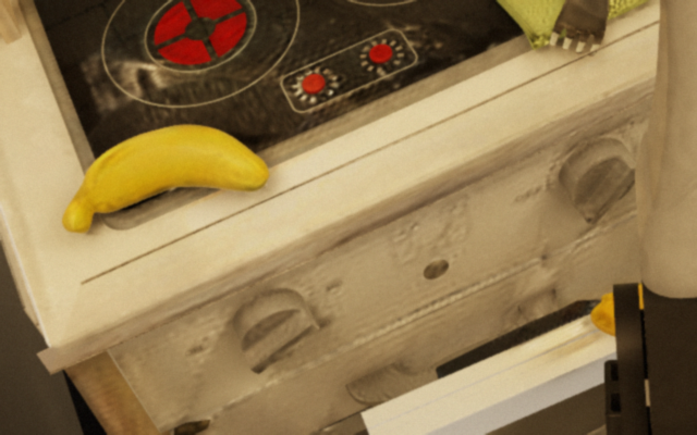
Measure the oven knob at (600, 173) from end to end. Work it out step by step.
True span ≈ 3.9 cm
Endpoints: (571, 203), (626, 148)
Span in pixels = √((626 - 571)² + (203 - 148)²) = 78 px
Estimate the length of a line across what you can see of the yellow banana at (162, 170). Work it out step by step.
True span ≈ 8.5 cm
Endpoints: (77, 191), (249, 149)
Span in pixels = √((249 - 77)² + (191 - 149)²) = 177 px
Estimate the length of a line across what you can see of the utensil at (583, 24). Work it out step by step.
True span ≈ 2.4 cm
Endpoints: (557, 18), (605, 30)
Span in pixels = √((605 - 557)² + (30 - 18)²) = 49 px
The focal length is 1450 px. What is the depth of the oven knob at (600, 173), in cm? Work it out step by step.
Distance from the camera = focal length · true span / span in pixels = 1450 · 3.9 / 78 = 72.5 cm
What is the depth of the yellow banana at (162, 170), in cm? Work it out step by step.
Distance from the camera = focal length · true span / span in pixels = 1450 · 8.5 / 177 = 69.6 cm
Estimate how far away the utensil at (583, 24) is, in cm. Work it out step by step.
Distance from the camera = focal length · true span / span in pixels = 1450 · 2.4 / 49 = 71.0 cm
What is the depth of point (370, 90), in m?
0.718
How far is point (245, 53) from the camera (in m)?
0.749
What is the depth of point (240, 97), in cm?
73.2
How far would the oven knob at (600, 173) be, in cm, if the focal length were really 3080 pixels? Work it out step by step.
Distance from the camera = focal length · true span / span in pixels = 3080 · 3.9 / 78 = 154.0 cm
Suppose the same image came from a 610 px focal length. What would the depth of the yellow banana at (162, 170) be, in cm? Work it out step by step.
Distance from the camera = focal length · true span / span in pixels = 610 · 8.5 / 177 = 29.3 cm
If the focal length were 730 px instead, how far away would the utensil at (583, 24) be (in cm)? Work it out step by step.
Distance from the camera = focal length · true span / span in pixels = 730 · 2.4 / 49 = 35.8 cm
